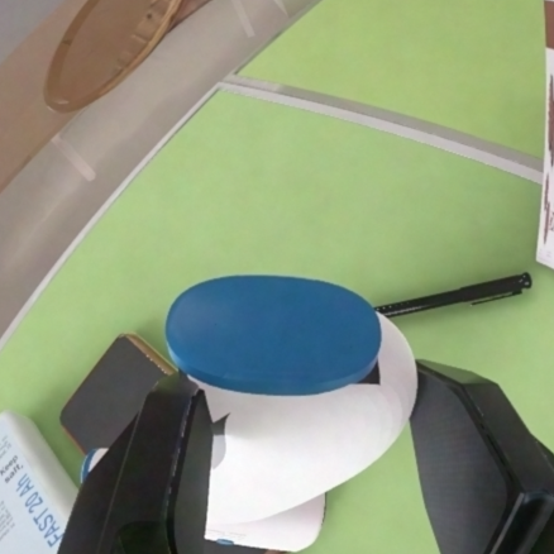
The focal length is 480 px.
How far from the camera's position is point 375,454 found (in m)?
0.10

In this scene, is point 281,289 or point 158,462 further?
point 281,289

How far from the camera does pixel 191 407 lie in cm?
7.2

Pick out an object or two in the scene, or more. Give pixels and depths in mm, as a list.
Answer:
- brown tray (110, 57): 1393 mm
- black pen (521, 281): 228 mm

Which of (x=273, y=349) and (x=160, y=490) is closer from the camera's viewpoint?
(x=160, y=490)

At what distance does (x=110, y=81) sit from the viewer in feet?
3.98

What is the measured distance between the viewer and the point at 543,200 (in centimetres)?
19.8

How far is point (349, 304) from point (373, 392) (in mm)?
16

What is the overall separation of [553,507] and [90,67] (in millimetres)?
1671

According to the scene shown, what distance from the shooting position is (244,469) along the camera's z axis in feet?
0.35

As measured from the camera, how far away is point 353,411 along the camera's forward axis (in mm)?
80

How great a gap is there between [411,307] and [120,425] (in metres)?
0.17

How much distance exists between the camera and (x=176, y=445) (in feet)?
0.20

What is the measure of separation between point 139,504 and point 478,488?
4.7cm

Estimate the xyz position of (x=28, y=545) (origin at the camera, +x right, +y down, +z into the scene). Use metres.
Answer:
(-0.143, 0.151, 0.221)

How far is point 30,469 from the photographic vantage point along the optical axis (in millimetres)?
247

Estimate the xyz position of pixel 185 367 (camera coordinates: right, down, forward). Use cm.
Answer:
(-1.5, 1.5, 7.7)
